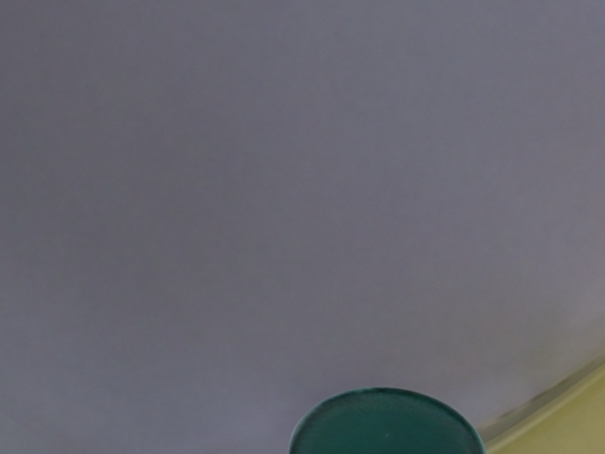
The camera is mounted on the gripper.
What is the depth value of the spot at pixel (330, 445)? Report lengths in cm. Roughly is fine. Return JSON.
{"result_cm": 6}
Tell me the distance between the camera and the spot at pixel (562, 412). Report lengths in cm. Roughly is fine. Return JSON.
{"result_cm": 12}
How far into the scene is the spot at pixel (590, 391), counting from the camera? Report lengths in cm. Roughly is fine. Return JSON.
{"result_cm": 12}
how far between the spot at pixel (527, 451) and the spot at pixel (590, 391)
Report lengths in cm. Roughly is fine. Return JSON.
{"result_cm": 4}
Which is farther away in this picture, the spot at pixel (390, 414) or the spot at pixel (527, 451)? Return JSON.
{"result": "spot at pixel (527, 451)"}
Camera-to-spot at pixel (353, 395) range? Report lengths in cm. Roughly is fine. Return JSON.
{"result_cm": 8}
How far does the camera sit from the spot at pixel (320, 428)? Report lengths in cm. Roughly is fine. Return JSON.
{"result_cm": 7}
Straight-line distance, the spot at pixel (320, 428) to the spot at pixel (353, 395)? Report lengths in cm. Roughly is fine. Return JSON.
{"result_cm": 1}
